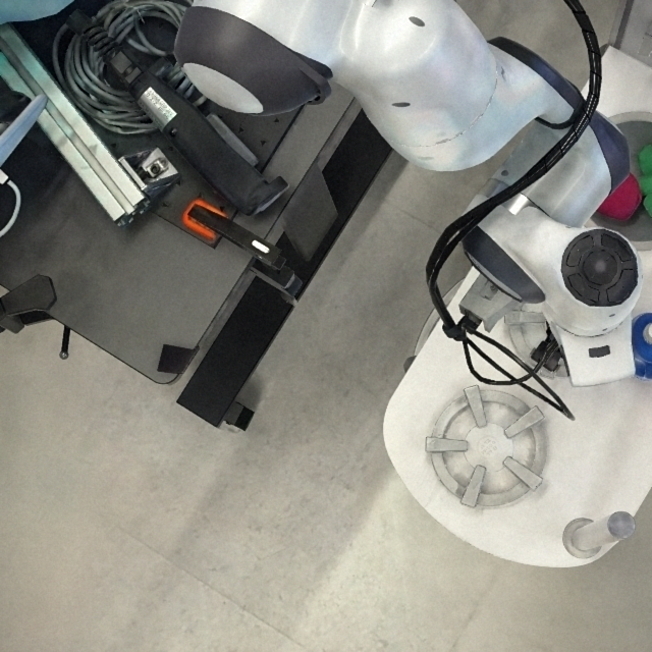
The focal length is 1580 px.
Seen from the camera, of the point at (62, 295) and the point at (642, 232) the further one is the point at (642, 232).
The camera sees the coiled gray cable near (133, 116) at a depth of 5.0 ft.
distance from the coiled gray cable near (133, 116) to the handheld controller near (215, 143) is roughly 0.3 ft
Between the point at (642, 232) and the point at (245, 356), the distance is 2.0 ft.
